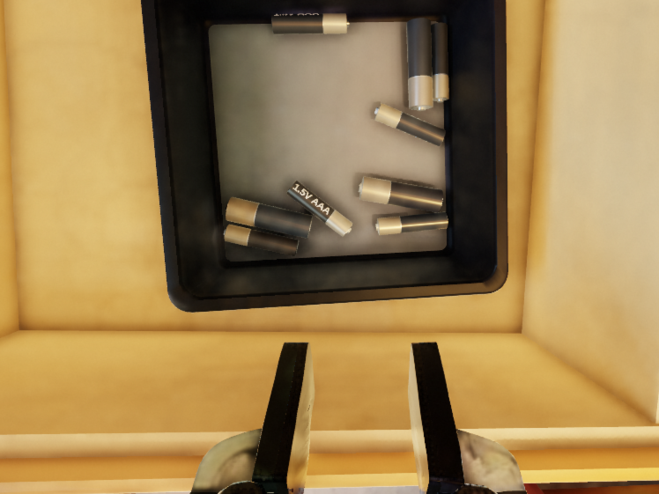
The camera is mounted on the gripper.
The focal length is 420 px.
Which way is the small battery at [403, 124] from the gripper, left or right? right
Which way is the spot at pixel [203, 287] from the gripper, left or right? left
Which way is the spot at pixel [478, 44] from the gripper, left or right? right
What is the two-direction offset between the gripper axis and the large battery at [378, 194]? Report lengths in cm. 1.0 cm to the right, 1.1 cm down
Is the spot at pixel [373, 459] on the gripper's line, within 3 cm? no
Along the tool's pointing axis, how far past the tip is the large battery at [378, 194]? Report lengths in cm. about 14.1 cm
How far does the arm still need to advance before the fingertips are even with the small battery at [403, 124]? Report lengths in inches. about 6.4 in
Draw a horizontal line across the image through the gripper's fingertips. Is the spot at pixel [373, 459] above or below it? below
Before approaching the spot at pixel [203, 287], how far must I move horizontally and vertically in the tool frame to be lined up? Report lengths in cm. 8.2 cm to the left, 4.4 cm down
